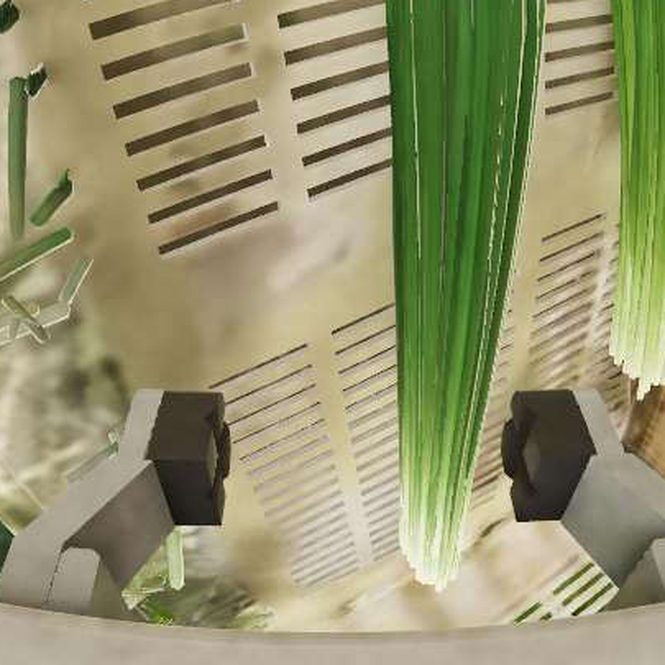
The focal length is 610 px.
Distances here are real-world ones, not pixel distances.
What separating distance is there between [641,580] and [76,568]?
0.250 ft

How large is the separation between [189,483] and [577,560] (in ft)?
1.310

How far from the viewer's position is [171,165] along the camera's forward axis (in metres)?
0.153

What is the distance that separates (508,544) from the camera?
408 mm

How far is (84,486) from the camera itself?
8.1cm

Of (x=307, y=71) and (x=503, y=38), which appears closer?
(x=503, y=38)

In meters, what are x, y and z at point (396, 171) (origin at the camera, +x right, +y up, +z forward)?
(0.020, 0.050, 0.183)

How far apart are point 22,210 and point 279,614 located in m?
0.280

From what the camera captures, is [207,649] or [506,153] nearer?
[207,649]

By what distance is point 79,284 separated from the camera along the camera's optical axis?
15.5 cm

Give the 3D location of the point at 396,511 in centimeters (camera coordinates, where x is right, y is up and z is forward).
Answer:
(3.5, -9.7, 32.0)

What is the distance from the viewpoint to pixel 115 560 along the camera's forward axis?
85mm

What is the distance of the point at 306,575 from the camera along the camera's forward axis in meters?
0.320

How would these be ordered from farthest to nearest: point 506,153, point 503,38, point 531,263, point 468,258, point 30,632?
point 531,263 > point 468,258 > point 506,153 > point 503,38 > point 30,632

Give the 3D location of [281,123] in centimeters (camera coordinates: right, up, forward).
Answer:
(-1.4, 5.7, 16.1)

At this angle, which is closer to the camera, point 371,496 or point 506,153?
point 506,153

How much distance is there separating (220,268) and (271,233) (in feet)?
0.060

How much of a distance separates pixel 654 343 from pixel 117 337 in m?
0.239

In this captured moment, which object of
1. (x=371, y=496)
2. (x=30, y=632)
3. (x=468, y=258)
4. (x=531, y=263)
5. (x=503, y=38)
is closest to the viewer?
(x=30, y=632)

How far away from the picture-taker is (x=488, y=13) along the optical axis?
0.128 metres

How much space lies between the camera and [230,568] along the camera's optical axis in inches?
10.96

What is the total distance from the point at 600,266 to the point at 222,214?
190 mm

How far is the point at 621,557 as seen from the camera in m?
0.086
